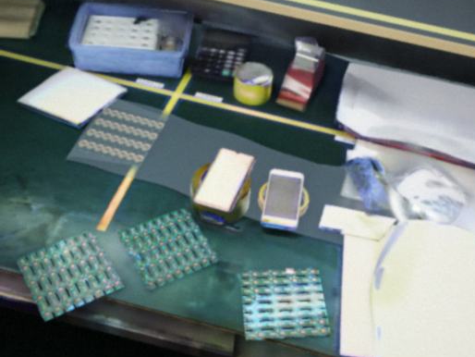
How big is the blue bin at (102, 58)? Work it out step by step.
Physical size ~ 26.2 cm
Edge pixels: (68, 34), (189, 44)
Apparent size = sqrt((189 - 68)**2 + (44 - 34)**2) = 121 px
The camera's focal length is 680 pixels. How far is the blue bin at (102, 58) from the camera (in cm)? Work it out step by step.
Depth = focal length * physical size / apparent size = 680 * 26.2 / 121 = 147.2 cm
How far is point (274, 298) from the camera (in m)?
1.144
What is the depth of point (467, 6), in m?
1.608
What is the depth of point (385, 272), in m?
1.179
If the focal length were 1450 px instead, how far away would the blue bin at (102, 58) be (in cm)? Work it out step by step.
Depth = focal length * physical size / apparent size = 1450 * 26.2 / 121 = 314.0 cm
